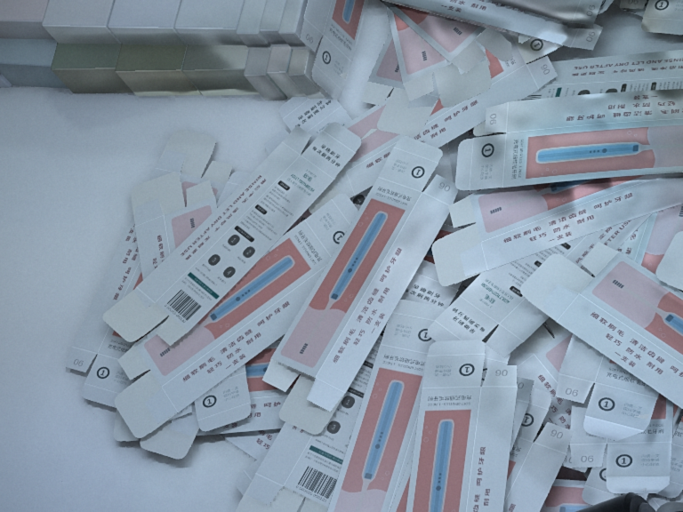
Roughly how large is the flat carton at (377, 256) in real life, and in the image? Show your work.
True size ≈ 24.9 cm
Edge pixels: (282, 420), (440, 149)
Size in the image = sqrt((440 - 282)^2 + (420 - 149)^2) = 314 px
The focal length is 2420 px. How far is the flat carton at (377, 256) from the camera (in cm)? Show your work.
Depth = focal length * true size / size in the image = 2420 * 24.9 / 314 = 191.9 cm
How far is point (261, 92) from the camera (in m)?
2.036
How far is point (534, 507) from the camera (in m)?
1.736
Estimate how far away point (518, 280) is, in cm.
183.2
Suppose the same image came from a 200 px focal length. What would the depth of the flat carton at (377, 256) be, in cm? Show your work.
Depth = focal length * true size / size in the image = 200 * 24.9 / 314 = 15.9 cm
